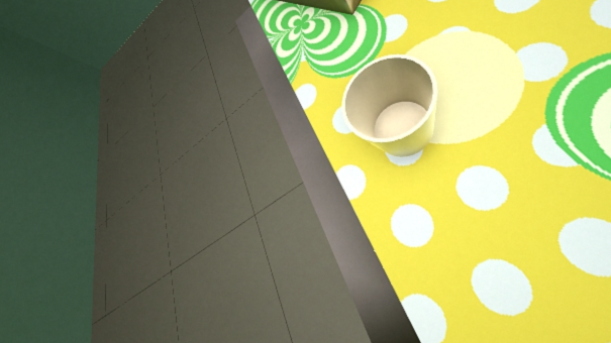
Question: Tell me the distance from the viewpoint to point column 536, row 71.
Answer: 123 millimetres

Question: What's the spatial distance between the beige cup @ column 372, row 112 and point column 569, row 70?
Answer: 112 millimetres

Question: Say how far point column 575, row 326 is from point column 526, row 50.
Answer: 147 millimetres

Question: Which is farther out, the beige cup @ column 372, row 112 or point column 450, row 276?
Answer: the beige cup @ column 372, row 112

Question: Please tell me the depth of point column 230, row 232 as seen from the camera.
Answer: 1170 millimetres

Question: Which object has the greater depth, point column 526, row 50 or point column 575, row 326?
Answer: point column 526, row 50

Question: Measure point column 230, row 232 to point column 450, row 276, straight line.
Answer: 1139 millimetres

